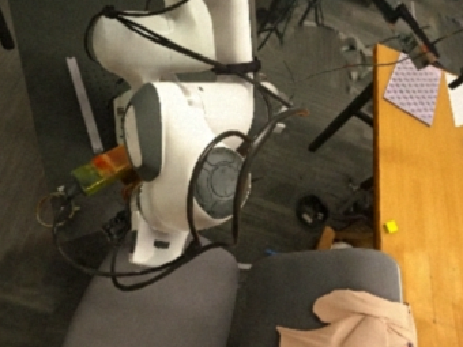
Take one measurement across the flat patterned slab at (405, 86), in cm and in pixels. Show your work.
Real span ≈ 19.0 cm
Opposite edges: (389, 80), (436, 99)
Span in pixels = √((436 - 389)² + (99 - 80)²) = 51 px
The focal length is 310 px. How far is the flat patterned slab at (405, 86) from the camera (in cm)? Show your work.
Distance from the camera = focal length · real span / span in pixels = 310 · 19.0 / 51 = 115.5 cm
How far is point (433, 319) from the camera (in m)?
0.757
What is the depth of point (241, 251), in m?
1.626
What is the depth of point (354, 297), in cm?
63.4
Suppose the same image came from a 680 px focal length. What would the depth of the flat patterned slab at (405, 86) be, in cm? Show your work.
Distance from the camera = focal length · real span / span in pixels = 680 · 19.0 / 51 = 253.3 cm
